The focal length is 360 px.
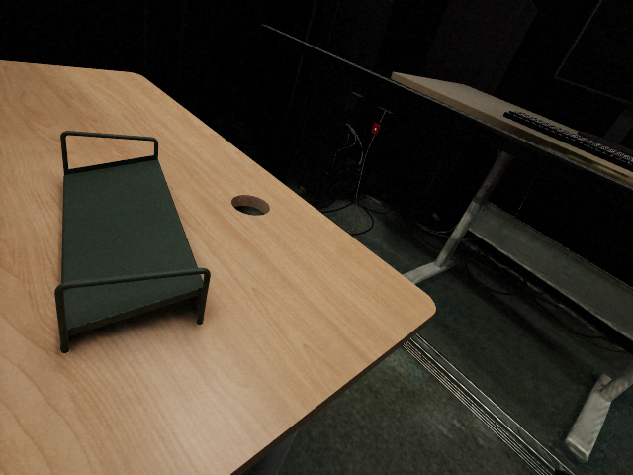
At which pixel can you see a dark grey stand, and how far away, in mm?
[123,255], 296 mm

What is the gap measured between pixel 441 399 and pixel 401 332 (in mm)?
910

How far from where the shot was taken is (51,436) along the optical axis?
7.87 inches

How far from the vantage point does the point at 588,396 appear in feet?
4.113

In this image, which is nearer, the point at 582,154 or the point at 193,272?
the point at 193,272

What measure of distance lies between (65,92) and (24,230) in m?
0.392

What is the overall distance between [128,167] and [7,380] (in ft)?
0.813

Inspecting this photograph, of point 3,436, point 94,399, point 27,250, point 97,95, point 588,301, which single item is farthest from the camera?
point 588,301

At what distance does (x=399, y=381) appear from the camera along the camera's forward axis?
3.649 feet

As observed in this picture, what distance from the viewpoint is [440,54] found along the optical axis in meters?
1.783

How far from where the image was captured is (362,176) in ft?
6.635

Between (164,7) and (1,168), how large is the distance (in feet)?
4.774

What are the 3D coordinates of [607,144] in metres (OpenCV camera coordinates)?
(0.931, -0.296, 1.150)

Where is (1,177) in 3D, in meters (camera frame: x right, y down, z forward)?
(-0.325, -0.062, 0.371)

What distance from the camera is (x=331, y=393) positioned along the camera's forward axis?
10.67 inches

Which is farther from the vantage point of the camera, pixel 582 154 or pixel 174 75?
pixel 174 75

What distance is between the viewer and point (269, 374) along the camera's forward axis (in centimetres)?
26.9

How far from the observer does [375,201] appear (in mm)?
2114
